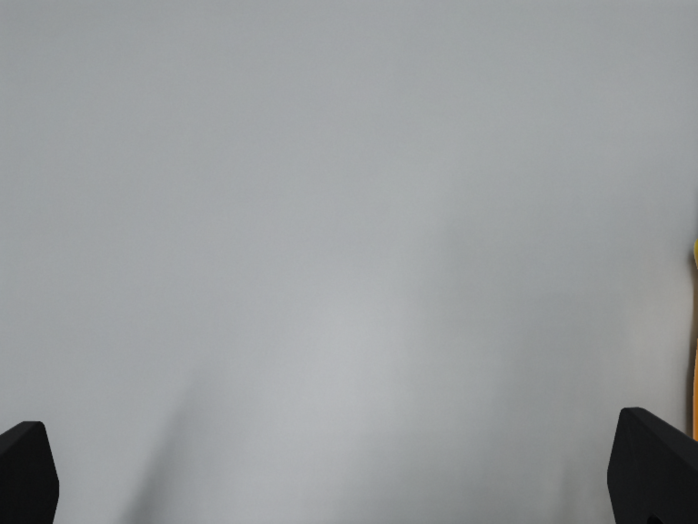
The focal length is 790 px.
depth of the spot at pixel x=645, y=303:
17.7 centimetres
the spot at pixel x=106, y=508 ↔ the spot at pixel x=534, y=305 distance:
10.1 centimetres
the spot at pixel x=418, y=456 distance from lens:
16.6 centimetres
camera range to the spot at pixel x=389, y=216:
18.4 centimetres
